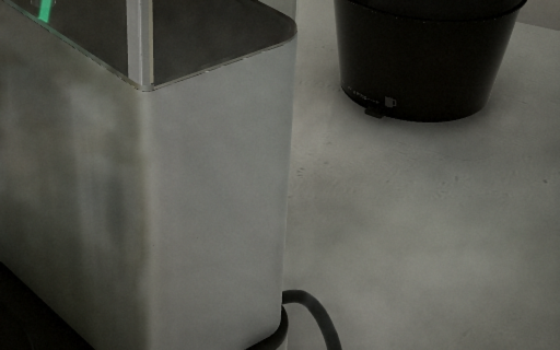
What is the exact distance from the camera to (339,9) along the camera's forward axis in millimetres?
778

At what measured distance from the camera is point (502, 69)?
86.1 centimetres

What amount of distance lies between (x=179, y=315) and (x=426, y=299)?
0.618 ft

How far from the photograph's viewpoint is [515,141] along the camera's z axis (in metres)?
0.772

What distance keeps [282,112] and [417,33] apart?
0.295m

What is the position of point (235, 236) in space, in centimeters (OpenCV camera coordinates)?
(-1.9, 2.6, 48.3)

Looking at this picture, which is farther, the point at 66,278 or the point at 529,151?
the point at 529,151

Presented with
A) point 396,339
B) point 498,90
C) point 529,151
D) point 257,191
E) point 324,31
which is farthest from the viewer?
point 324,31

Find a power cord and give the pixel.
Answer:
[312,303]

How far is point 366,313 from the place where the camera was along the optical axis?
61.2cm

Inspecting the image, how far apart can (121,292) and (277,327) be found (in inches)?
3.50

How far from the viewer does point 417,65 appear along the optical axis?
2.485ft

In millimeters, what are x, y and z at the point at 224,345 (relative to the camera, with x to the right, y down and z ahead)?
(-25, 76, 511)

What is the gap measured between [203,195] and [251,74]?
52 mm

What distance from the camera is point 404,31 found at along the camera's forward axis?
2.438 feet

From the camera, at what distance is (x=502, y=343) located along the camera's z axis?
0.596 meters

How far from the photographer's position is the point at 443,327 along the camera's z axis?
60.5cm

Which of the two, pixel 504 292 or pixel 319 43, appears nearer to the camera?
pixel 504 292
